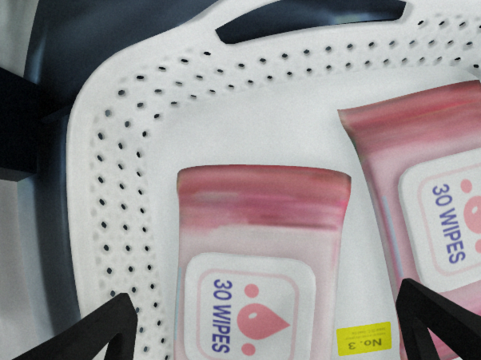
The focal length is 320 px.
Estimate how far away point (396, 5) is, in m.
0.176
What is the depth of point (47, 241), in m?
0.218
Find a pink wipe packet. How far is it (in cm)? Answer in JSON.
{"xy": [275, 324], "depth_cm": 15.6}
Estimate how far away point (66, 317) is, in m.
0.214
